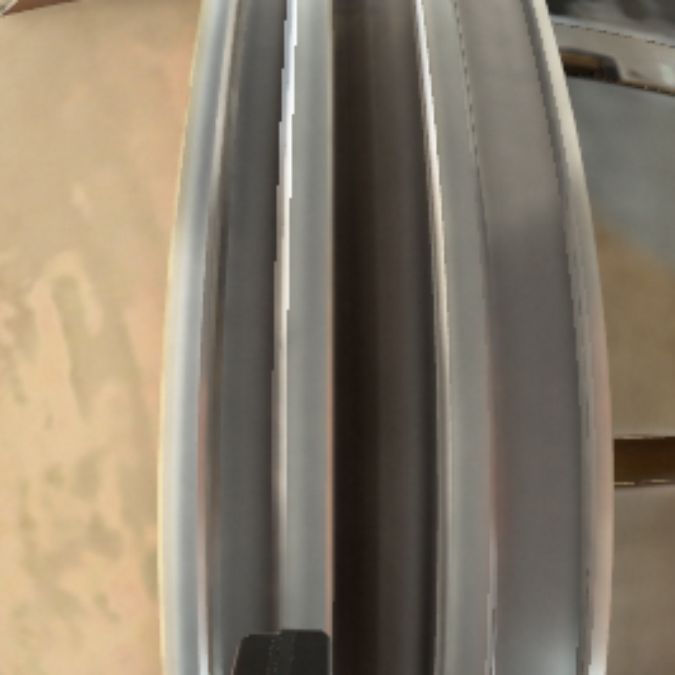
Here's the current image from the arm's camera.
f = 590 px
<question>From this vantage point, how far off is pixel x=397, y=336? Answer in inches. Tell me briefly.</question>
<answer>The camera sees pixel x=397, y=336 at a depth of 4.6 in.</answer>
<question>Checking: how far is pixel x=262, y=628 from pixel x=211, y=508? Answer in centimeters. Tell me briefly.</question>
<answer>The real-world distance between pixel x=262, y=628 and pixel x=211, y=508 is approximately 2.2 cm.</answer>
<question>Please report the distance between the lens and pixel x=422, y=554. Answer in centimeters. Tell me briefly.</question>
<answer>The camera sees pixel x=422, y=554 at a depth of 10.8 cm.</answer>
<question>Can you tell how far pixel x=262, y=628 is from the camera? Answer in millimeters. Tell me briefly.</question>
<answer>Pixel x=262, y=628 is at a depth of 90 mm.</answer>
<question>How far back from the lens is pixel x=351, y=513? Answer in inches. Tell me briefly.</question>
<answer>Pixel x=351, y=513 is at a depth of 4.3 in.</answer>
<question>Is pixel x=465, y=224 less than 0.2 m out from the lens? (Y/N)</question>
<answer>Y</answer>
